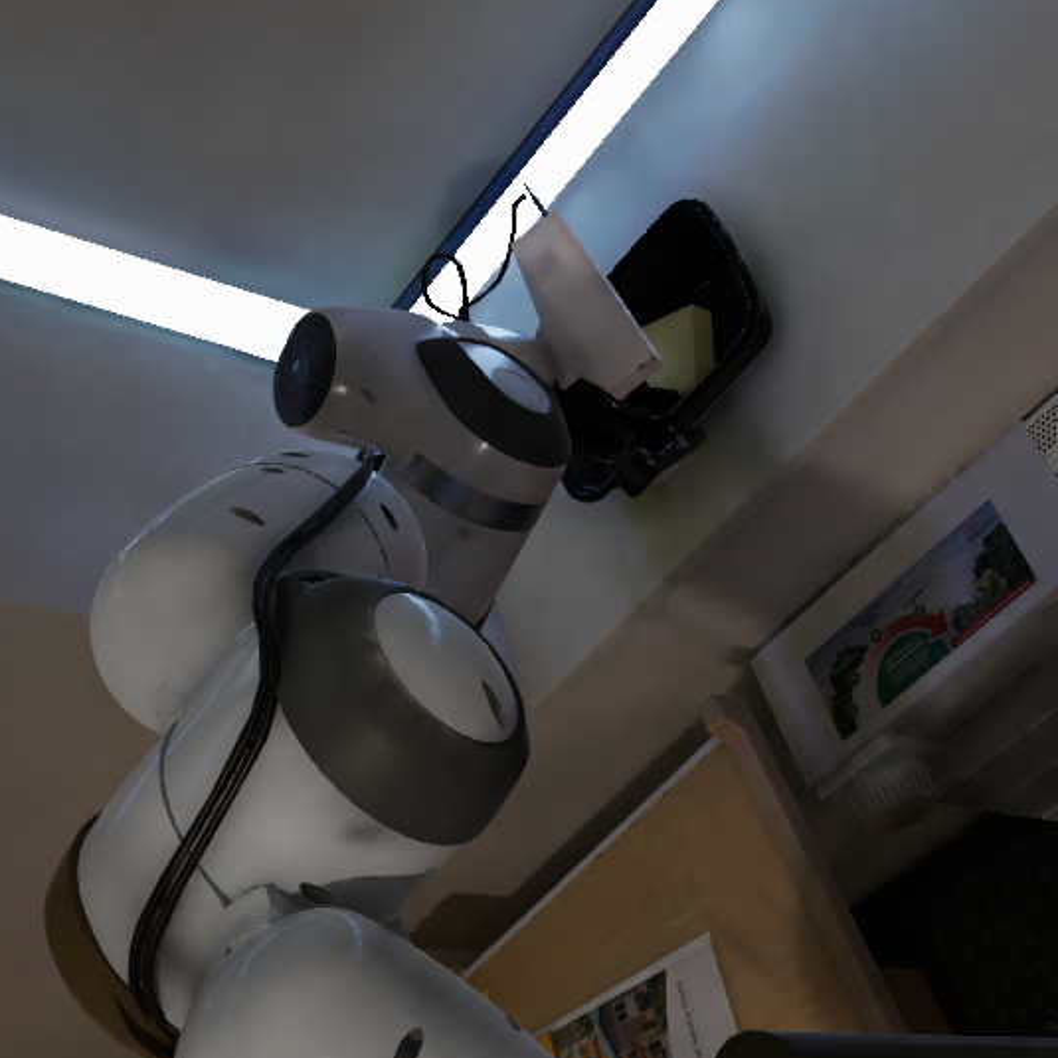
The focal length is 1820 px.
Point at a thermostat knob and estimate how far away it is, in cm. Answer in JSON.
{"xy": [910, 792], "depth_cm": 136.1}
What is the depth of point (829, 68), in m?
1.30
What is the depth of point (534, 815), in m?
1.60
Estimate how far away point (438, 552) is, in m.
1.03
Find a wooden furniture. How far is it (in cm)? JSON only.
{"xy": [788, 918], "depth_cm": 128.4}
